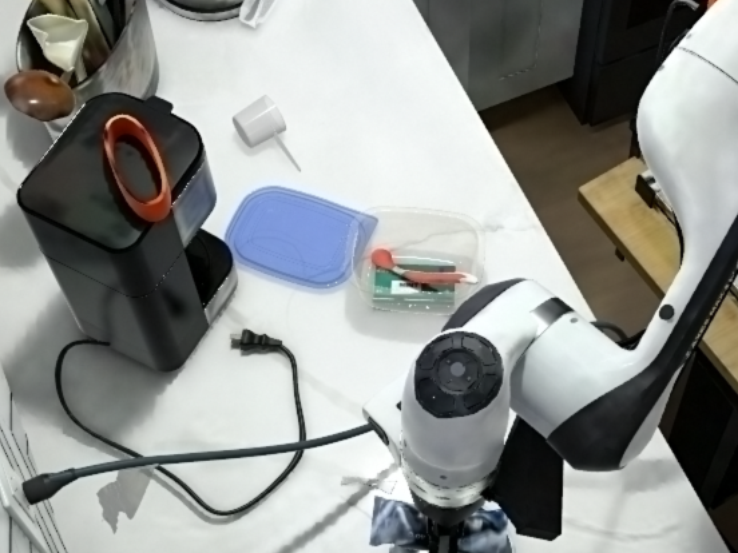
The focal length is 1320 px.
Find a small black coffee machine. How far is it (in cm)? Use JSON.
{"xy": [153, 270], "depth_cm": 130.9}
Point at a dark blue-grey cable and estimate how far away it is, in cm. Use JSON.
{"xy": [34, 493], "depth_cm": 116.1}
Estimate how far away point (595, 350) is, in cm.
105.2
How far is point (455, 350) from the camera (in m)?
1.010
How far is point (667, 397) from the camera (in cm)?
106.5
